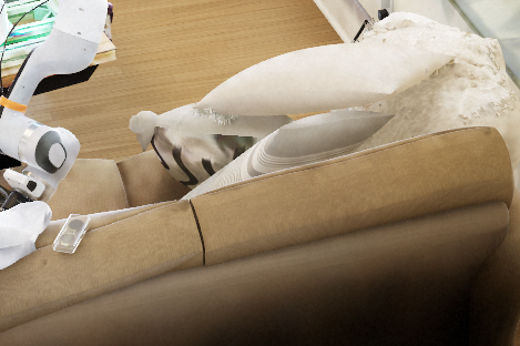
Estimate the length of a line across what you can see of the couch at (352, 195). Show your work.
Physical size ≈ 15.9 cm
Opposite edges: (345, 155), (359, 230)
Size in the image = √((359 - 345)² + (230 - 155)²) = 76 px
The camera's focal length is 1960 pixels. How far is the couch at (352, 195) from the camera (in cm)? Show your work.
Depth = focal length × physical size / size in the image = 1960 × 15.9 / 76 = 410.1 cm
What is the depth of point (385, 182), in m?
4.021
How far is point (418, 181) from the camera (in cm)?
402.5
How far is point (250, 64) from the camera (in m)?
6.084
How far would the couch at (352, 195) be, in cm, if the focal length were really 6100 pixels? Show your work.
Depth = focal length × physical size / size in the image = 6100 × 15.9 / 76 = 1276.2 cm
